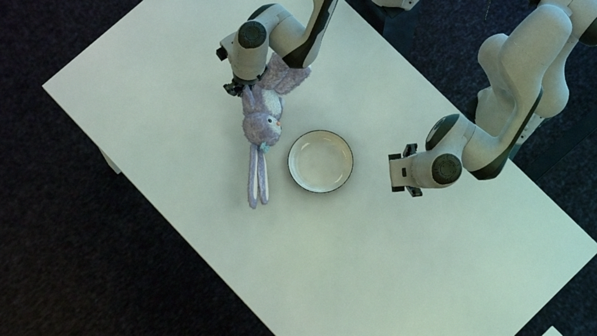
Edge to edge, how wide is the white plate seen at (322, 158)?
0.18m
